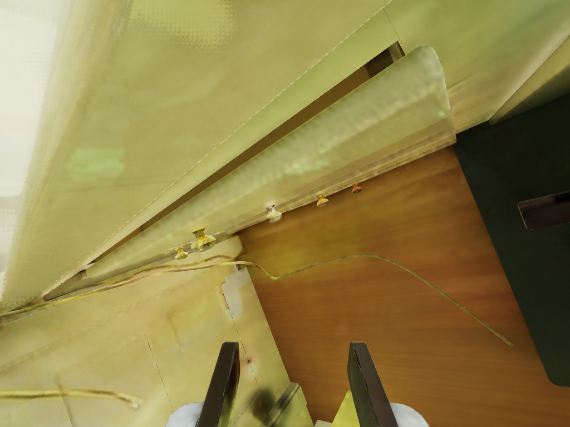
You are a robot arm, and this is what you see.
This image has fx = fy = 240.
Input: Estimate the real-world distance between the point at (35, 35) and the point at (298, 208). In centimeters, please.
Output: The point at (298, 208) lies at a distance from the point at (35, 35) of about 108.9 cm.
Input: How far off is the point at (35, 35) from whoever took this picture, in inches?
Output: The point at (35, 35) is at a depth of 1.7 in.
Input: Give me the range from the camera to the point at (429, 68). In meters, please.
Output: The camera is separated from the point at (429, 68) by 0.088 m.
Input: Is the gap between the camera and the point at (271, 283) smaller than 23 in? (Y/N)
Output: N
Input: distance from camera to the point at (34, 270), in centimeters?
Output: The depth of the point at (34, 270) is 19.0 cm.
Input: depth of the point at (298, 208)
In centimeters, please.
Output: The estimated depth of the point at (298, 208) from the camera is 112.8 cm.
